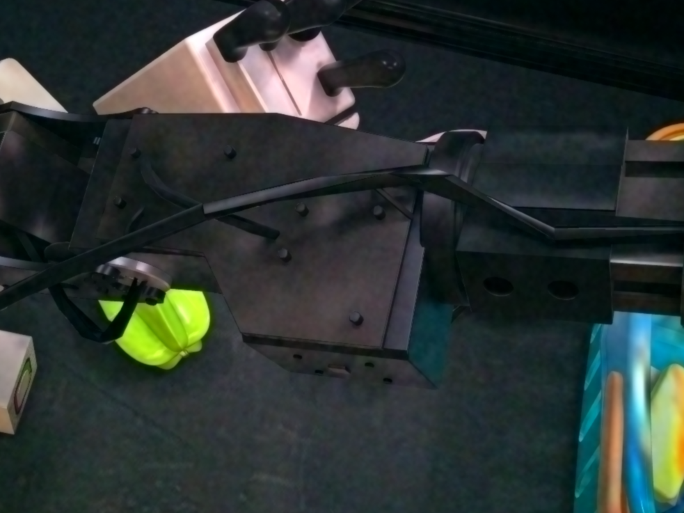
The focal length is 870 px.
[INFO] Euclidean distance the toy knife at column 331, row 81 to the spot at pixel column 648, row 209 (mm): 238
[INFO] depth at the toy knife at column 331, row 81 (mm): 420
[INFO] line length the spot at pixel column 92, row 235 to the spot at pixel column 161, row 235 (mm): 47
